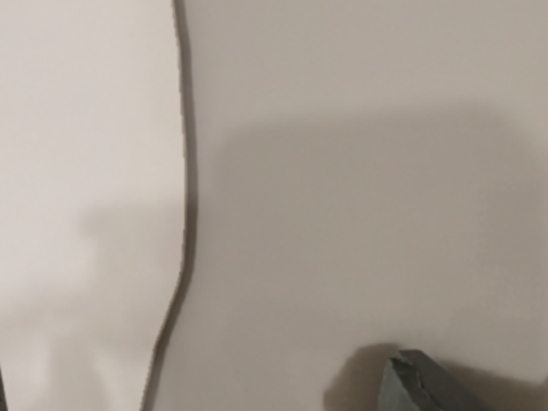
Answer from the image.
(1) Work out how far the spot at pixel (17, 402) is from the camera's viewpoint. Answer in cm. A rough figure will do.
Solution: I'd say 14 centimeters.
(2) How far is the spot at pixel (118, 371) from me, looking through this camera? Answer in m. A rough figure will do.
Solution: Close to 0.13 meters.
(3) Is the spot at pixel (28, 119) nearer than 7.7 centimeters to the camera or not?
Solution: no
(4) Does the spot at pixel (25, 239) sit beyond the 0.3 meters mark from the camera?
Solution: no
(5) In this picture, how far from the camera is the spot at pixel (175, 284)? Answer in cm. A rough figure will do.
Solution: It's 13 centimeters away.
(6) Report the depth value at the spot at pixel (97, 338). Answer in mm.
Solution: The spot at pixel (97, 338) sits about 135 millimeters away.
